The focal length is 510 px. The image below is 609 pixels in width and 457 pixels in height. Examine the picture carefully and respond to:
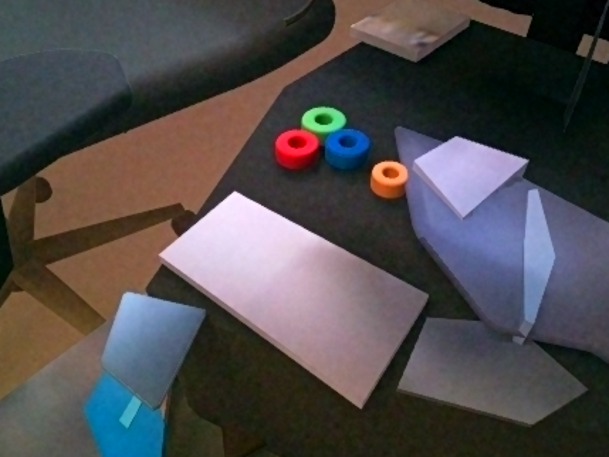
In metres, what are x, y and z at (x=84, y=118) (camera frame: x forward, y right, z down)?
(0.383, -0.163, -0.081)

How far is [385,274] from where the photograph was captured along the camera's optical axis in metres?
0.328

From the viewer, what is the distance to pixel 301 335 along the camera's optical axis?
0.974 ft

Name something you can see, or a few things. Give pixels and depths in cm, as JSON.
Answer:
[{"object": "green ring", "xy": [313, 118], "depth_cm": 43.4}, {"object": "red ring", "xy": [291, 155], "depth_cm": 40.1}, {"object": "blue ring", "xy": [355, 145], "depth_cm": 41.6}, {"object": "board", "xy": [345, 348], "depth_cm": 29.1}]

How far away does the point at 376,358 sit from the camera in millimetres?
287

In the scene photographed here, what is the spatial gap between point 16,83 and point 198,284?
0.768ft

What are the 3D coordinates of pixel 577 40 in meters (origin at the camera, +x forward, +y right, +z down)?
(0.586, 0.310, -0.213)

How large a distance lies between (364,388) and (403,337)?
4.2 centimetres

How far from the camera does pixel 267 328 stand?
30.0 cm

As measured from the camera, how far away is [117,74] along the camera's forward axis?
42.1cm

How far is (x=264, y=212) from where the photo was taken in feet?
1.204

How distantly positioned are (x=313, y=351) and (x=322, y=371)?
13 mm

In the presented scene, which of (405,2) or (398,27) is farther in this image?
(405,2)

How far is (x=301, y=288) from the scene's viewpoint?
320 mm

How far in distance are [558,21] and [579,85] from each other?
0.592 ft

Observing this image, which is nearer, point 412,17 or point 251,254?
point 251,254

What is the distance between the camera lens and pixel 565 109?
0.465 meters

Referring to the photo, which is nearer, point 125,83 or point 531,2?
point 125,83
